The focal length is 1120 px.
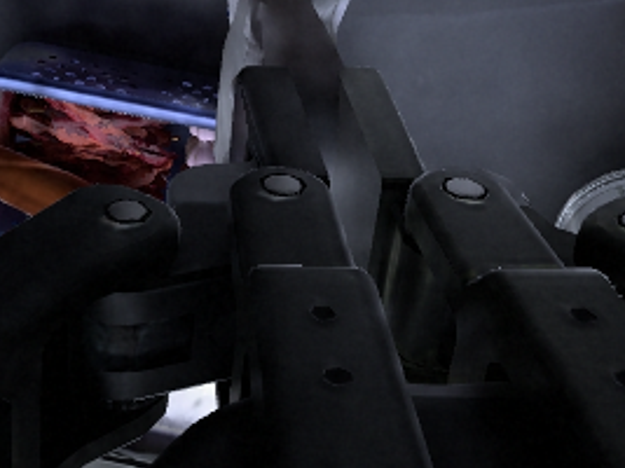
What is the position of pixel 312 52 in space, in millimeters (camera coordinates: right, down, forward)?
(0, -26, 165)

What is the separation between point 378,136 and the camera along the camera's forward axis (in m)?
0.15

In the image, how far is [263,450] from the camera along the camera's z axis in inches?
3.46

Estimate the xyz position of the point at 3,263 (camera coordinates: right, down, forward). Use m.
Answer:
(-0.030, 0.003, 0.107)

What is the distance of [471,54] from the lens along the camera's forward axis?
50.3 cm

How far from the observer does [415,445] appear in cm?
8.6

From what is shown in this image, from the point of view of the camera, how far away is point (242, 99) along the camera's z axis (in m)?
0.16

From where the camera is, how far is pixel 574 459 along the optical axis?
0.09 metres

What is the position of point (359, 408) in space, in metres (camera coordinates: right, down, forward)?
(0.003, 0.013, 0.089)

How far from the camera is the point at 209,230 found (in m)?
0.13

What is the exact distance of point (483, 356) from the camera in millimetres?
110

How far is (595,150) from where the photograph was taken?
1.772ft
